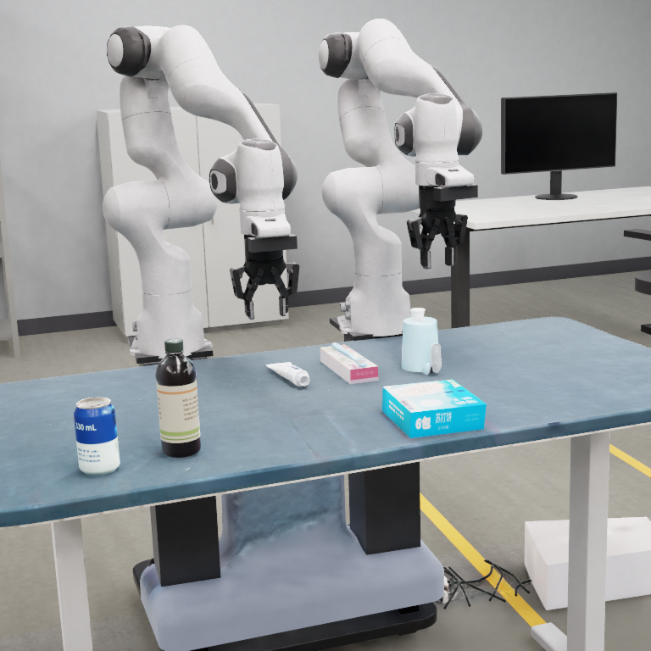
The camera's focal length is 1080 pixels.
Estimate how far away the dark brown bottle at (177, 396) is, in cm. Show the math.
Real span ~ 17.6 cm
Edges: (174, 352), (182, 457)
Span in pixels = sqrt((182 - 174)**2 + (457 - 352)**2) = 105 px
Distance from the camera = focal length * real span / span in pixels = 1080 * 17.6 / 105 = 181.0 cm
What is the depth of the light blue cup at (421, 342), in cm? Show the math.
Real span ~ 10.5 cm
Edges: (421, 321), (421, 372)
Span in pixels = 372 - 321 = 51 px
Distance from the camera = focal length * real span / span in pixels = 1080 * 10.5 / 51 = 222.4 cm
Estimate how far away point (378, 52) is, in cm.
236.7
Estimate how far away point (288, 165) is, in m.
2.176
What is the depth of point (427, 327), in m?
2.224
